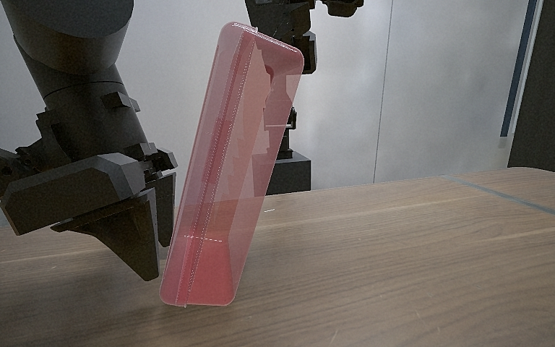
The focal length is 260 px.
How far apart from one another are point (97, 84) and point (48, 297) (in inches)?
7.37

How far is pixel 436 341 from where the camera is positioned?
173 millimetres

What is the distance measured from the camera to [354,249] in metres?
0.281

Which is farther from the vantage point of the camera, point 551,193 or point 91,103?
point 551,193

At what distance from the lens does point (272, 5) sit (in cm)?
21.2

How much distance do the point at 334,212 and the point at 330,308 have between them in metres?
0.182

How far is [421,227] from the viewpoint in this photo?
323mm

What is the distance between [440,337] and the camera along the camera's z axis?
0.176m

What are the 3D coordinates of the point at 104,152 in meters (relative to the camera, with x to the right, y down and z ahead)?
(-0.131, -0.016, 0.197)

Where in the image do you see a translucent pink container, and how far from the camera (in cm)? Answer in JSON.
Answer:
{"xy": [216, 254], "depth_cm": 18.7}

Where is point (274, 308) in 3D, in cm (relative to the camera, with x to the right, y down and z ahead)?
(-0.3, 10.6, 20.6)

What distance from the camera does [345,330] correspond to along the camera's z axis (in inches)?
7.24

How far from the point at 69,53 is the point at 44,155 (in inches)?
3.51

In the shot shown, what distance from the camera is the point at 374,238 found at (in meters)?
0.301

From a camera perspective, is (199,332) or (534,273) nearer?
(199,332)

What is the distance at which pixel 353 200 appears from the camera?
0.414m

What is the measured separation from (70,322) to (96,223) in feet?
0.292

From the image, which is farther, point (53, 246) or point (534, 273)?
point (53, 246)
